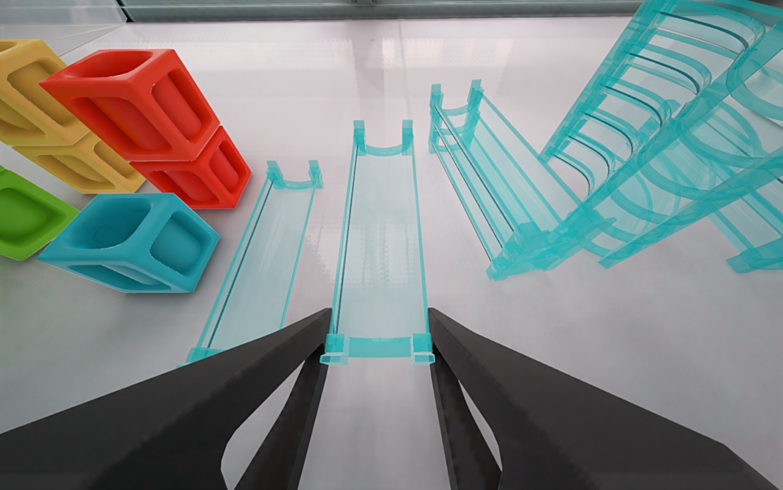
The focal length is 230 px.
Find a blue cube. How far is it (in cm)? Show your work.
Location: (174, 240)
Opposite edges: (112, 288), (149, 193)
Apparent span = √((149 - 112)² + (288 - 193)²) = 102 px
Real span ≈ 6.1 cm
Distance from the camera = focal length · real span / apparent span = 230 · 6.1 / 102 = 13.8 cm
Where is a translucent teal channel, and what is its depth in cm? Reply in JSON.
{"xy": [534, 198], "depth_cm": 13.6}
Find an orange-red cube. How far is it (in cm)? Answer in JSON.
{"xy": [215, 185], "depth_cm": 16.2}
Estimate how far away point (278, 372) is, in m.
0.053
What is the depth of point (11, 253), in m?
0.152
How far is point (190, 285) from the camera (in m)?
0.142
